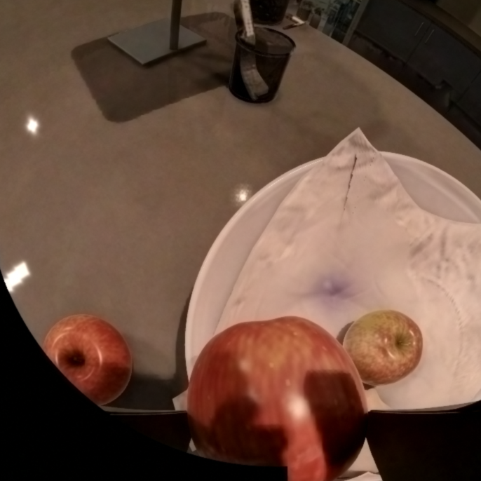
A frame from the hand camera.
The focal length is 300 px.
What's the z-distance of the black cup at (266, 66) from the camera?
Roughly 16.5 inches
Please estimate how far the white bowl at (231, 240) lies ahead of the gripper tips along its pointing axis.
Roughly 5.4 inches
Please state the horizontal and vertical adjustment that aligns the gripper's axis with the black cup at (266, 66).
Left by 0.6 inches and up by 10.5 inches
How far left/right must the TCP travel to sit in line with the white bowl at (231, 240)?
Left by 1.4 inches
